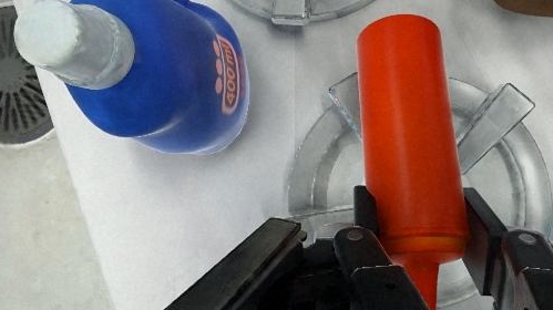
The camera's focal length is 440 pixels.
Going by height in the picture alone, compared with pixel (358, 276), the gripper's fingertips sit higher.
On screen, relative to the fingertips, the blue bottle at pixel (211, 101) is higher.
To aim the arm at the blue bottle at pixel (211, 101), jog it 0.079 m to the left and 0.037 m up.
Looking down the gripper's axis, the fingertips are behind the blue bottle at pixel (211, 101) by 0.017 m.
